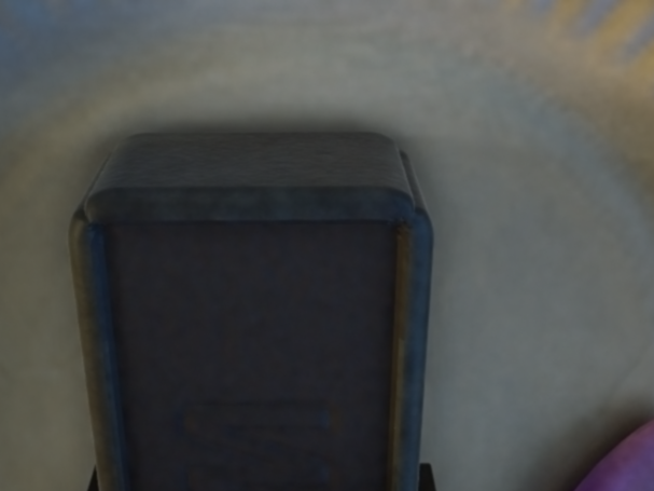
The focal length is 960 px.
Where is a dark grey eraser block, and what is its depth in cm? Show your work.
Location: (185, 341)
Endpoints: (88, 411), (423, 411)
Apparent span = 423 - 88 = 335 px
Physical span ≈ 4.9 cm
Depth = focal length · physical span / apparent span = 960 · 4.9 / 335 = 14.0 cm
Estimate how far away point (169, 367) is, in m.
0.14
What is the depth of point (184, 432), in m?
0.15
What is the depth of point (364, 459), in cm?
14.8
